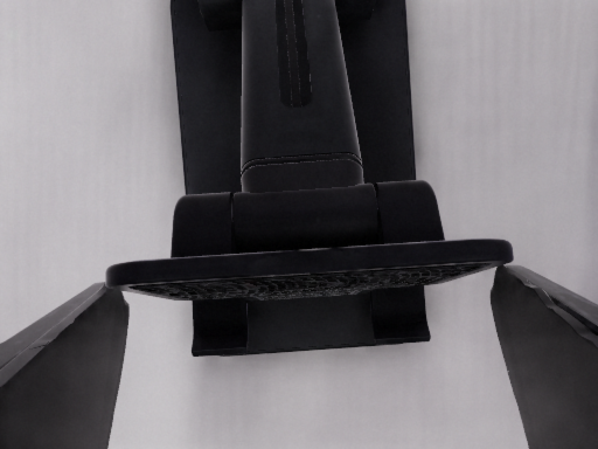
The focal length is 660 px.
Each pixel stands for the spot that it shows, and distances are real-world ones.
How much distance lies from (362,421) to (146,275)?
0.428 feet

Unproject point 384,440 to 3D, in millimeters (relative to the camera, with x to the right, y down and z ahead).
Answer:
(28, 70, 214)

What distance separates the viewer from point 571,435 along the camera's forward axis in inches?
4.36

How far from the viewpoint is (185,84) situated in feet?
0.642

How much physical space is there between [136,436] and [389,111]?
0.131 m

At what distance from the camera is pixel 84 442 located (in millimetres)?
122

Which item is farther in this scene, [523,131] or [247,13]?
[523,131]

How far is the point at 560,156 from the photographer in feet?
0.682

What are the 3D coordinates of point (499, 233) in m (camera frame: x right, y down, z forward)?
(0.064, 0.003, 0.209)

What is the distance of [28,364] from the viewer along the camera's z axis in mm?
99

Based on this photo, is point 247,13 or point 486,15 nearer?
point 247,13

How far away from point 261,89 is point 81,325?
6.1cm

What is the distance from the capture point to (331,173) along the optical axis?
0.124 metres

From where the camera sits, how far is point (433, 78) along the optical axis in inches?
8.11

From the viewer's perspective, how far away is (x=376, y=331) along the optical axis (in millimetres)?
193

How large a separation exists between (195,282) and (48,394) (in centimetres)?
3.0

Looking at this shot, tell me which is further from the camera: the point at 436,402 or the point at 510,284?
the point at 436,402
